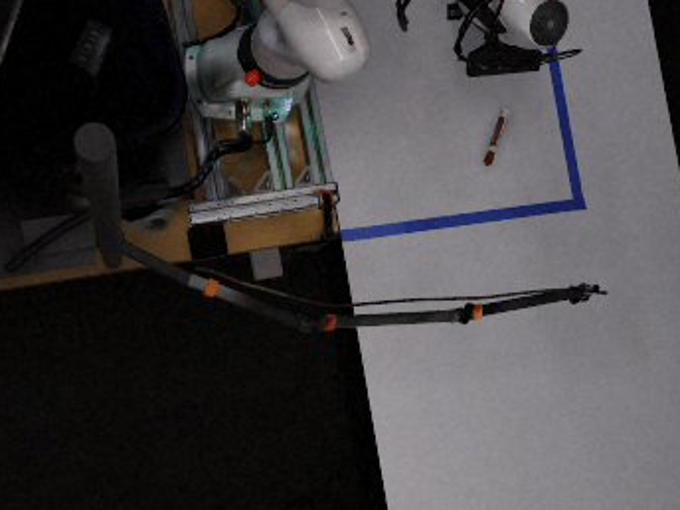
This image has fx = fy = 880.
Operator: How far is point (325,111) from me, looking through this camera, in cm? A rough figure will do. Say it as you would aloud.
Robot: one hundred seventy centimetres
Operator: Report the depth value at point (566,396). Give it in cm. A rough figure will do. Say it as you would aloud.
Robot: one hundred seventy-four centimetres
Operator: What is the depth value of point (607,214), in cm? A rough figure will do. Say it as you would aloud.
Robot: one hundred eighty-one centimetres
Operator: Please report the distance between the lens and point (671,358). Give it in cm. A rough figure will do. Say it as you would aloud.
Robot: one hundred eighty centimetres
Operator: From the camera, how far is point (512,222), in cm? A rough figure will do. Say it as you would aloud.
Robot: one hundred seventy-six centimetres
